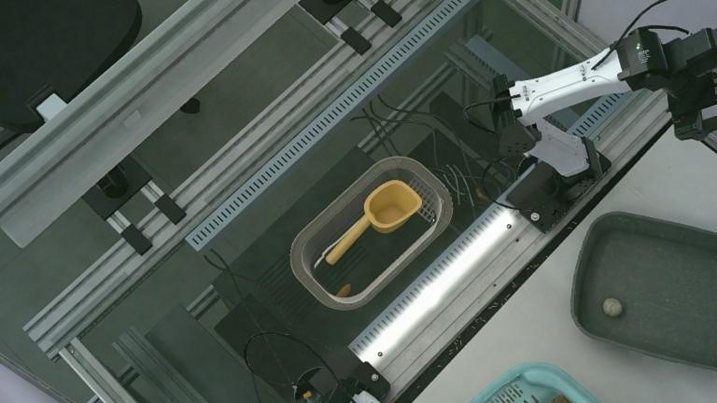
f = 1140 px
The spot at pixel (277, 65) vs the spot at pixel (584, 296): how much deeper into the scene is the first? Answer: 1.10 m.
The spot at pixel (28, 359) vs the tub located at (312, 252): how much deeper into the scene is the first? Answer: 0.78 m.
The yellow scoop located at (387, 210) vs the spot at pixel (88, 127): how much deeper into the scene is the first? Answer: 0.99 m.
